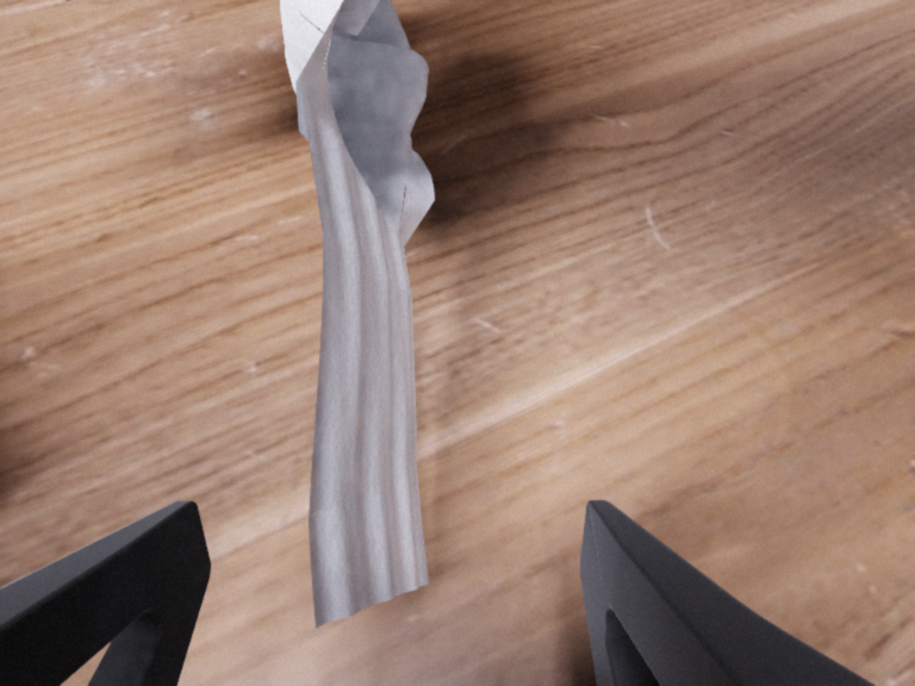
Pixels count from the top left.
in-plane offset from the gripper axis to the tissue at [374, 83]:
left 1 centimeter and up 6 centimeters
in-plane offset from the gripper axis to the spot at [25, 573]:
left 9 centimeters and down 4 centimeters
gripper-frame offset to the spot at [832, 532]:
right 10 centimeters, down 3 centimeters and forward 4 centimeters
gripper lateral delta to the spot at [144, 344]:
left 8 centimeters
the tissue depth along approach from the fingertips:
11 centimeters
